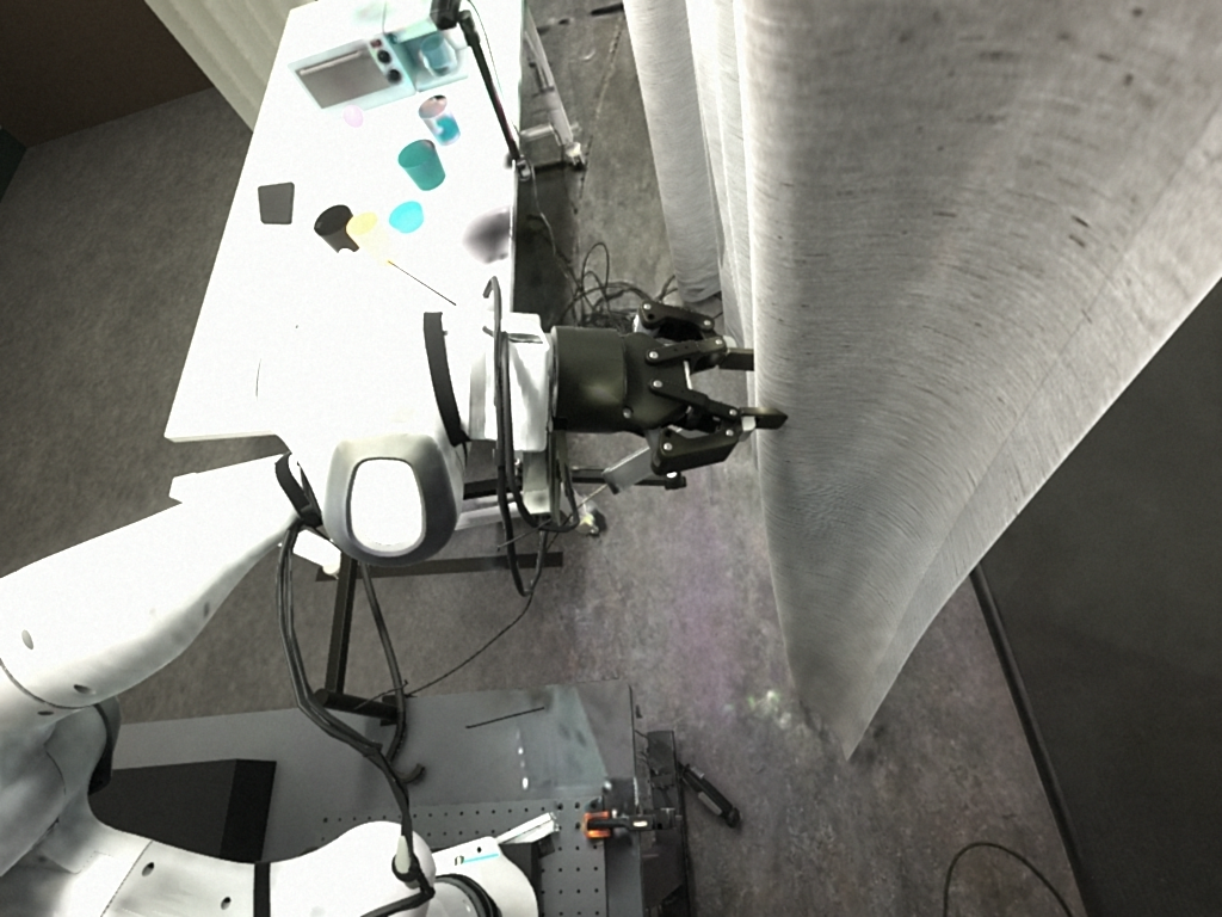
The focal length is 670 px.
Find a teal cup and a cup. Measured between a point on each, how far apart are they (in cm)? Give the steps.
Teal cup: at (421, 172), depth ≈ 185.4 cm
Cup: at (439, 117), depth ≈ 190.0 cm
Offset in the image plane ≈ 18.0 cm
Depth offset = 190.0 - 185.4 = 4.6 cm
Straight-line distance = √(offset in the image plane² + depth offset²) = √(18.0² + 4.6²) = 18.6 cm
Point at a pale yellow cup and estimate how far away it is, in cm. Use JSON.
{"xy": [374, 232], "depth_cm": 172.2}
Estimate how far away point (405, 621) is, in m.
2.174
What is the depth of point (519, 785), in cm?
100.1
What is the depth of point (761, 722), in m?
1.783
